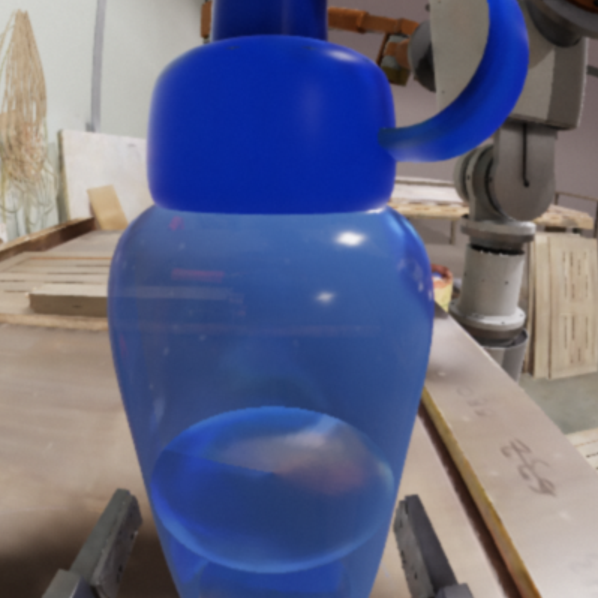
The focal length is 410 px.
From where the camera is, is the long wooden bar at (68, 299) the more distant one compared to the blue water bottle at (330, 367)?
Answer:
yes
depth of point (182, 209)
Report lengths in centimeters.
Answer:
8.6 cm
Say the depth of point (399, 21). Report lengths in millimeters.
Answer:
804 mm
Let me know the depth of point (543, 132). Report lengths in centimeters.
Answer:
46.9 cm
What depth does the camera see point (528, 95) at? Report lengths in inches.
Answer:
16.0 in
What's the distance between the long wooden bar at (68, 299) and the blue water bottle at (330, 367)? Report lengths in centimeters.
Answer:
50.3 cm
